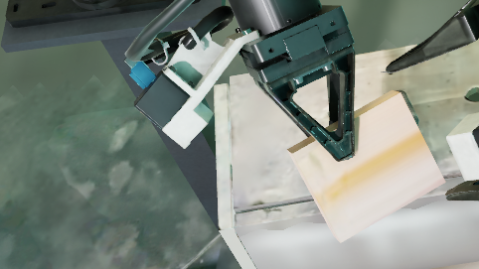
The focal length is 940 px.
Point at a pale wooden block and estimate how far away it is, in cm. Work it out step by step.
Pixel: (359, 185)
Edge pixels: (313, 196), (421, 135)
Apparent size = √((421 - 313)² + (196 - 135)²) = 124 px
Real size ≈ 8.7 cm
Depth = focal length × real size / apparent size = 940 × 8.7 / 124 = 66.0 cm
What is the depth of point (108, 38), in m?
0.905
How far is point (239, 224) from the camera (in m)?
0.762
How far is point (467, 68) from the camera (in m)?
0.793
